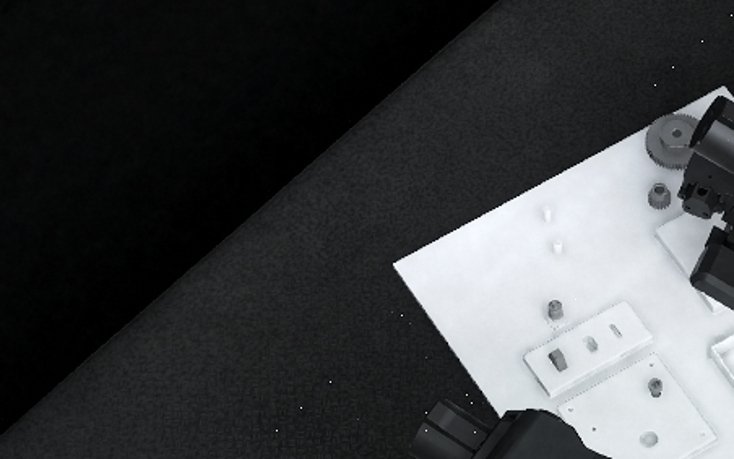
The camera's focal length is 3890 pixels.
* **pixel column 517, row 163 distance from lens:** 3.85 metres
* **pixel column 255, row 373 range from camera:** 3.74 metres
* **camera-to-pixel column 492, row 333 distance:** 3.74 metres
